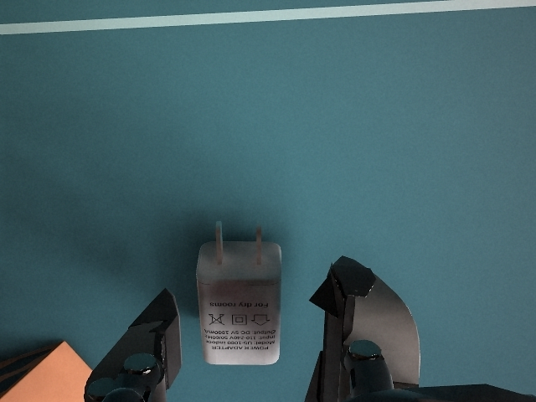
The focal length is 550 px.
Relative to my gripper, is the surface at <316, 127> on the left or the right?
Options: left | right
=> right
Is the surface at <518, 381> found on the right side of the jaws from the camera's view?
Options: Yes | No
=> Yes
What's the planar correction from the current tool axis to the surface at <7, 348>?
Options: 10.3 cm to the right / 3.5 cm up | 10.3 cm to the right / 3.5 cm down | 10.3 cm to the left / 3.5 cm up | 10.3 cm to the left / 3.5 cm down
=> 10.3 cm to the left / 3.5 cm down
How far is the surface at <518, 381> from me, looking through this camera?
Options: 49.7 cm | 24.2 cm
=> 24.2 cm
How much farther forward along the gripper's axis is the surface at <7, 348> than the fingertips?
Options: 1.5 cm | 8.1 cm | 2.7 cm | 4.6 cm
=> 2.7 cm
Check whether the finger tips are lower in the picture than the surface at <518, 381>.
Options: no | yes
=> no
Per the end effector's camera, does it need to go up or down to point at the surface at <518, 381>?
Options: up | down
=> down
